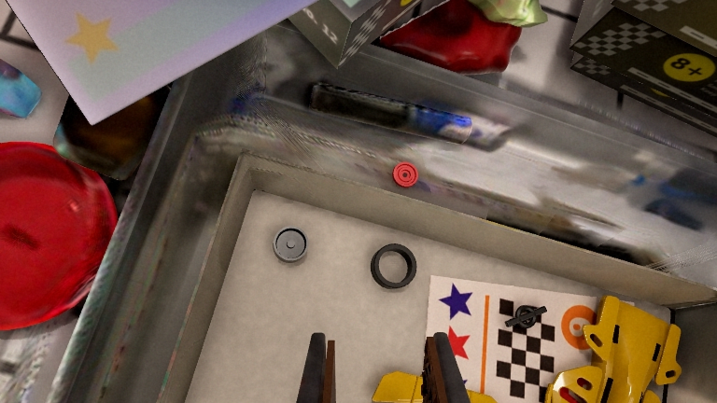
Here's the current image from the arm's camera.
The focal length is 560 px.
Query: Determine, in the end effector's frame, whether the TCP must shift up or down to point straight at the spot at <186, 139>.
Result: Up.
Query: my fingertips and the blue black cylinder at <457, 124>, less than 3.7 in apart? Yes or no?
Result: No.
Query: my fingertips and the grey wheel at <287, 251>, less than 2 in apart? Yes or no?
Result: No.
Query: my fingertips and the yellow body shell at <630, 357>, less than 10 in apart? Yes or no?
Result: Yes.
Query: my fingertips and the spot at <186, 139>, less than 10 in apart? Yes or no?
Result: Yes.
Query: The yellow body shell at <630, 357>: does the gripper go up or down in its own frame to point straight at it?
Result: Down.
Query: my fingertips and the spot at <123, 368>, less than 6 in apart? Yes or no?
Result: Yes.
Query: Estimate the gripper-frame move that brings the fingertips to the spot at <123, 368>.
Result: 4.1 in to the left, 1.6 in down, 2.2 in forward.
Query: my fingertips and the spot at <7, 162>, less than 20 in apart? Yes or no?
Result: Yes.
